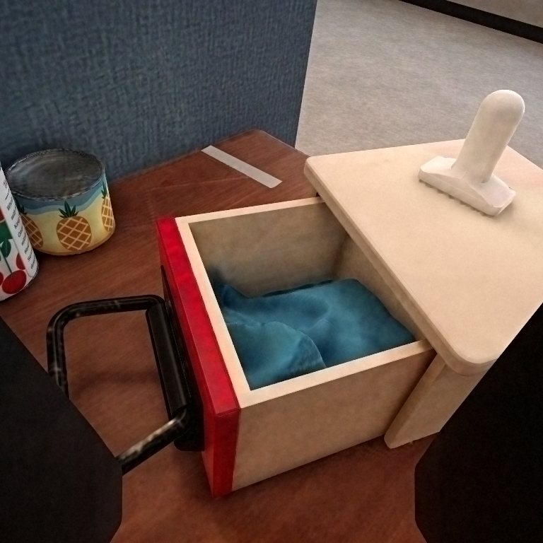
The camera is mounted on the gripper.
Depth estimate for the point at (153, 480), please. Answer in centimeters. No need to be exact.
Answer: 21 centimeters
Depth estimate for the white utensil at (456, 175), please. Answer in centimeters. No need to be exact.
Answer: 23 centimeters
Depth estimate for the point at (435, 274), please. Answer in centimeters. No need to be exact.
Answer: 19 centimeters
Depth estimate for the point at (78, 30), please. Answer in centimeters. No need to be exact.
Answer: 30 centimeters
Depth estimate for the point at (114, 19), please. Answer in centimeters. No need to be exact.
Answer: 31 centimeters
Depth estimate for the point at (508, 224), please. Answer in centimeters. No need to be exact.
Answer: 22 centimeters
